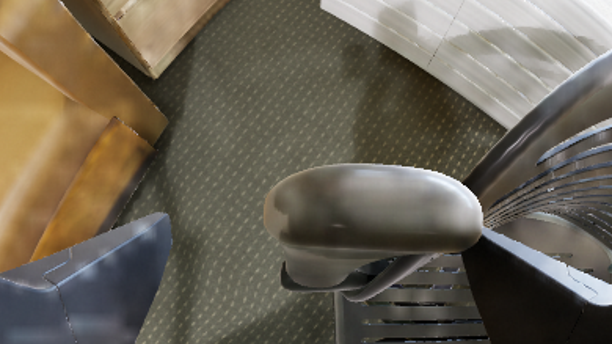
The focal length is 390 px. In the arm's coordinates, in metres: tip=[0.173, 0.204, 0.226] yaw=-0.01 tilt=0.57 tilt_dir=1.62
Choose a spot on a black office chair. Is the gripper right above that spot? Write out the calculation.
Black office chair: at (597, 189)
Where the gripper would land: (312, 253)
Error right in the image: about 0.239 m
Error up in the image: about 0.051 m
Image right, in the arm's axes = (cos(yaw), sin(yaw)) = (cos(-0.01), sin(-0.01)) = (1.000, -0.010)
Image up, in the arm's axes = (-sin(yaw), cos(yaw)) = (0.010, 1.000)
Move = error right * image right + error up * image up = 0.239 * (1.000, -0.010) + 0.051 * (0.010, 1.000) = (0.240, 0.049) m
Goal = tip + move = (0.173, 0.204) + (0.240, 0.049) = (0.413, 0.253) m
Length of the move = sqrt(0.240^2 + 0.049^2) = 0.245 m
Lined up (within 0.02 m)? 0.245 >= 0.02, so no
